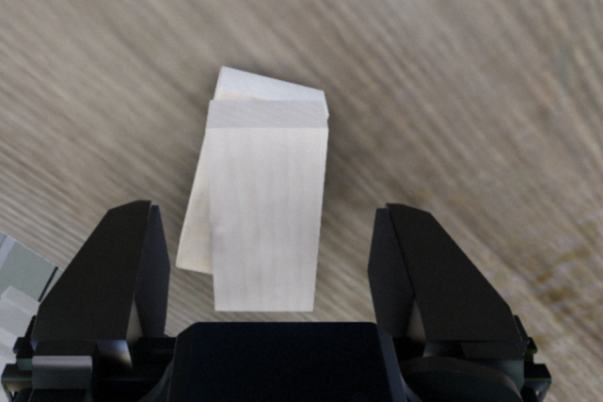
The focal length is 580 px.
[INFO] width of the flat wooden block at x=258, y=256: 2.8 centimeters
